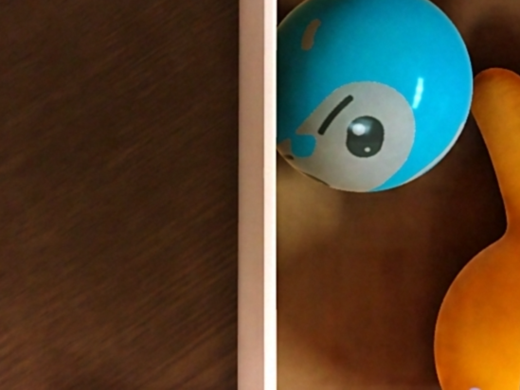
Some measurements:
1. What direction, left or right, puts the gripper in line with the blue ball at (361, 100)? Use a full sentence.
With the gripper as reference, the blue ball at (361, 100) sits to the right.
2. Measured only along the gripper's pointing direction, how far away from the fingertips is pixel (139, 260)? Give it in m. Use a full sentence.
The fingertips would draw level with pixel (139, 260) after a forward move of 0.142 m.
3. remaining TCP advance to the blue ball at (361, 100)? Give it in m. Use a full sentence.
The axial distance from the jaws to the blue ball at (361, 100) is 0.102 m.
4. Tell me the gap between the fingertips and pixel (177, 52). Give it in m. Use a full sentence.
The Euclidean distance from the gripper fingertips to pixel (177, 52) is 0.165 m.
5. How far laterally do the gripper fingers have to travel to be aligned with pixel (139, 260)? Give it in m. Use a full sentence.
The lateral move that lines the hand up with pixel (139, 260) is 0.022 m to the left.
